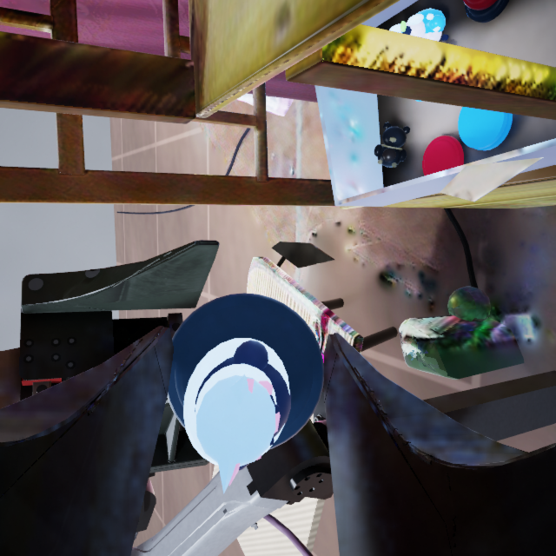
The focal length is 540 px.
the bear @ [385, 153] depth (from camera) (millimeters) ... 526
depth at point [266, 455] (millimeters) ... 519
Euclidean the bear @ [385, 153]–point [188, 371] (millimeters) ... 422
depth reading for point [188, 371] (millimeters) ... 151
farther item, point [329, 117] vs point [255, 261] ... point [255, 261]
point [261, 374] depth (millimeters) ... 131
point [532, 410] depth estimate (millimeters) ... 712
